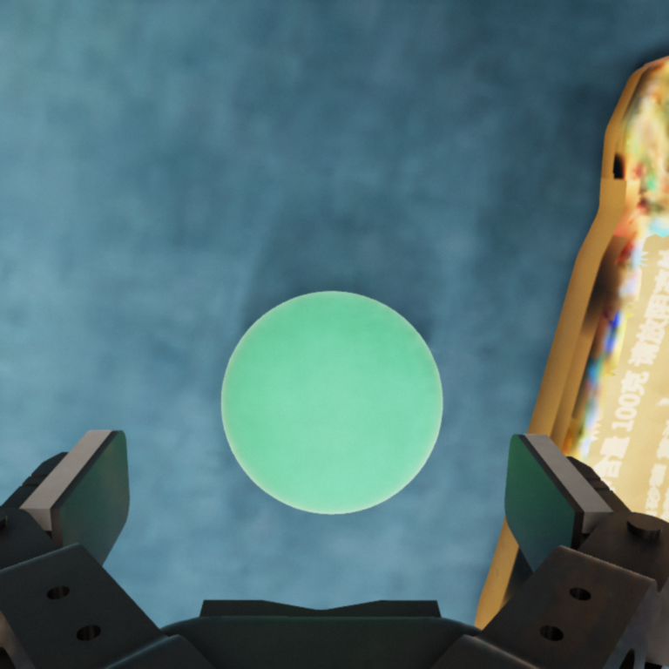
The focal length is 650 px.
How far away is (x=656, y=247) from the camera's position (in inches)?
7.33

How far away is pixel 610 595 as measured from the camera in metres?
0.08

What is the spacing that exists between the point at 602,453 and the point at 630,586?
12.9cm

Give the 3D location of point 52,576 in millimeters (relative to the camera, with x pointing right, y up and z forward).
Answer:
(-34, -29, 79)

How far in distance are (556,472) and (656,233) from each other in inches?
3.82

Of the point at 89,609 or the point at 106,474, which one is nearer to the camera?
the point at 89,609

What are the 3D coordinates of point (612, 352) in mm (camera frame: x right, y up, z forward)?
(82, -5, 192)

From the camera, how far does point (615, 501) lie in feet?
0.40

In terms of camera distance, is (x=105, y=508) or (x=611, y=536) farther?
(x=105, y=508)

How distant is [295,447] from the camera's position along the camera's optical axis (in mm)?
160

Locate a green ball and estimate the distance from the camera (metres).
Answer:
[315, 382], 0.159 metres

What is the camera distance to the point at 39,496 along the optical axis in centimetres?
11.1

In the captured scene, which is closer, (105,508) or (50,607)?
(50,607)

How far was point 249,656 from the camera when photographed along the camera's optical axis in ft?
0.25

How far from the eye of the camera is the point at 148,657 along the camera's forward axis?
6.3 cm

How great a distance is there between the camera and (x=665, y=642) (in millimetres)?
99

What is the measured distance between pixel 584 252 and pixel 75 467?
164 millimetres
